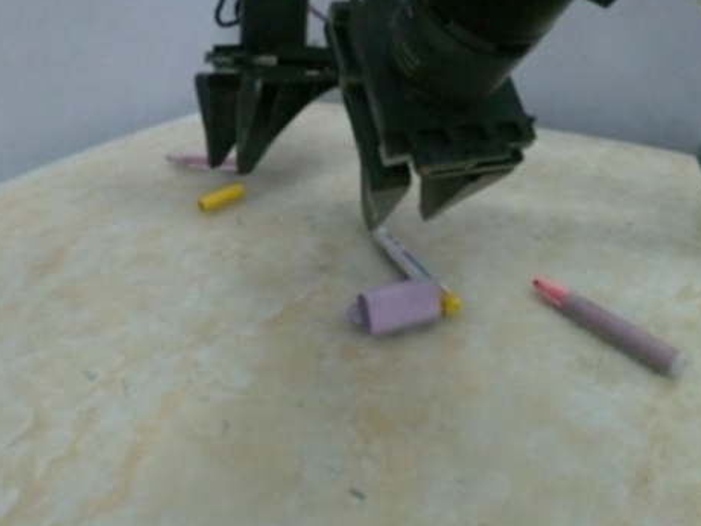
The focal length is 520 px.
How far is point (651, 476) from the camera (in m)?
0.171
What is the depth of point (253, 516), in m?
0.162
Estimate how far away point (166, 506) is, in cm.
16.2
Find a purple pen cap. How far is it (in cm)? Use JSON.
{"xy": [383, 313], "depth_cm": 25.3}
